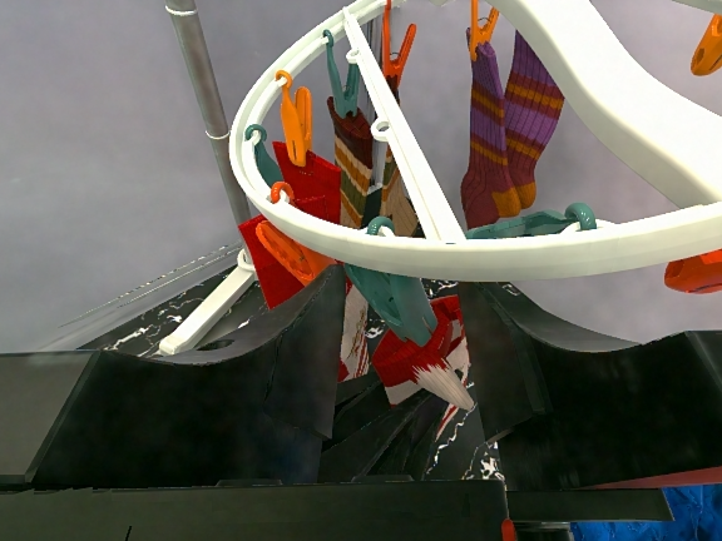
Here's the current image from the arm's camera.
Looking through the camera, the white oval hanger @ (647,117) is about 9.8 cm away.
Looking through the camera, the point at (568,83) is about 12.6 cm away.
Looking through the camera, the point at (29,155) is about 42.2 cm away.
